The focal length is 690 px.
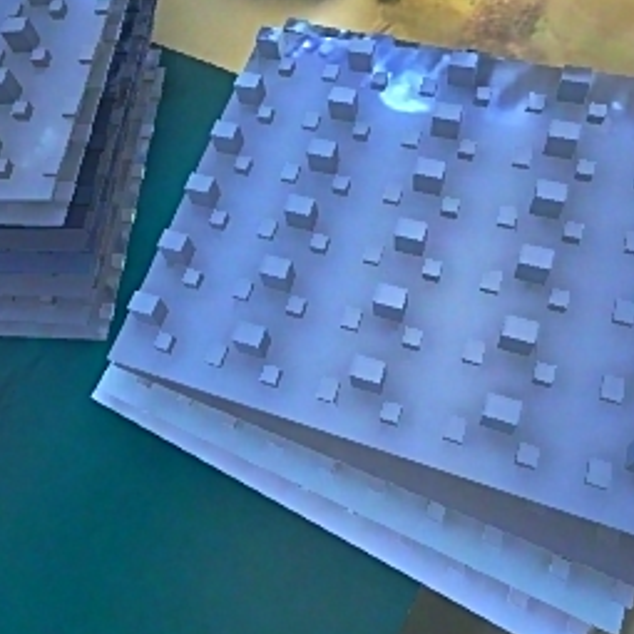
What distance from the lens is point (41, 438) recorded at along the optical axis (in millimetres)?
281

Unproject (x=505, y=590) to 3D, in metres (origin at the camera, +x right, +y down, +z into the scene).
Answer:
(0.060, 0.087, 0.243)

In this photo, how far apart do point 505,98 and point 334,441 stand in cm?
13.8

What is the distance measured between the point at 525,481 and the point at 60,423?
0.18 m

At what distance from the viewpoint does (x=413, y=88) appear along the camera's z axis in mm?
262

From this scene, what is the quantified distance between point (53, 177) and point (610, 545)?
0.20 m

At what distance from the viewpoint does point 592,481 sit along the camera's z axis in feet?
0.66

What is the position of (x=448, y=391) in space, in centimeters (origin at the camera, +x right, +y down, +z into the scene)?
(3.8, 2.1, 21.6)

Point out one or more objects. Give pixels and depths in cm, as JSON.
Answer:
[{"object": "pale blue panel", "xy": [443, 197], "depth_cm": 24.2}]

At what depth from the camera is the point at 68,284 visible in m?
0.28

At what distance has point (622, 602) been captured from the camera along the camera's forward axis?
225 mm

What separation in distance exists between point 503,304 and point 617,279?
35 millimetres

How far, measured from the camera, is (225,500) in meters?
0.26

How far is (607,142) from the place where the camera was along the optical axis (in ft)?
0.80

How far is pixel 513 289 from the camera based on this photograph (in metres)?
0.23

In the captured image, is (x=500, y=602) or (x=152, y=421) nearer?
(x=500, y=602)
